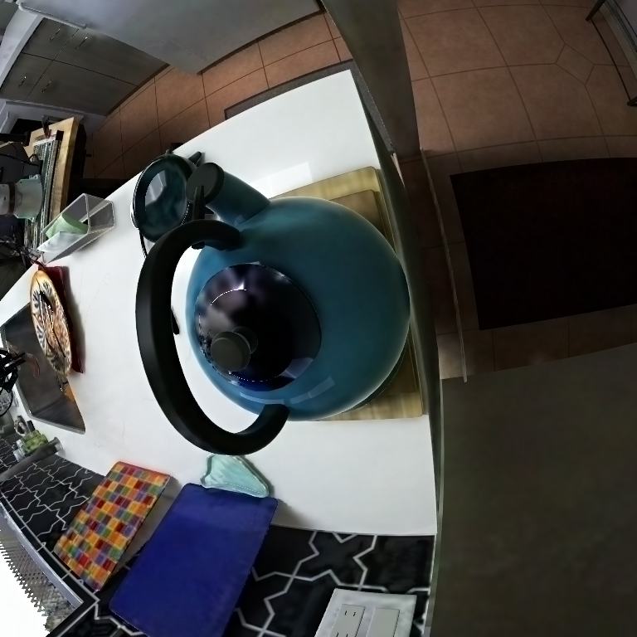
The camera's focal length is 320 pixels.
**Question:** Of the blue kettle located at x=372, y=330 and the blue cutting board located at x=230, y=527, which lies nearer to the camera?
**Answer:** The blue kettle is closer to the camera.

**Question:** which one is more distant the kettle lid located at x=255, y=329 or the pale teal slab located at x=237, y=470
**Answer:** That's the pale teal slab.

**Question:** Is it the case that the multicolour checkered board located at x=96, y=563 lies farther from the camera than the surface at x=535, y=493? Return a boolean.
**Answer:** false

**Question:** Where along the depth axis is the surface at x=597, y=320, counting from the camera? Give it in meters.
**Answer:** About 0.96 m.

